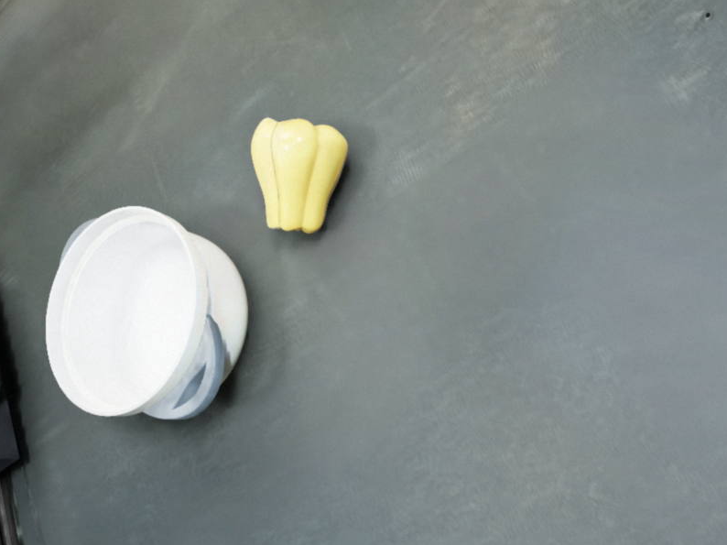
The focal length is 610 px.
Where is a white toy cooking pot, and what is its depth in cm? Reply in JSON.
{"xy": [124, 326], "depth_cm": 40.7}
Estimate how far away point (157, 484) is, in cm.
38.3
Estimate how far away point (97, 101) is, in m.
0.466
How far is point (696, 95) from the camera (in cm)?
26.4
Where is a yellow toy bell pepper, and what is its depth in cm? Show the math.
Position in the image: (261, 147)
Opposite edges: (263, 119), (267, 225)
Span in the image = sqrt((267 - 263)^2 + (225 - 119)^2) = 106 px
Real span: about 5.5 cm
Distance from the camera = focal length * real span / span in the image = 610 * 5.5 / 106 = 31.7 cm
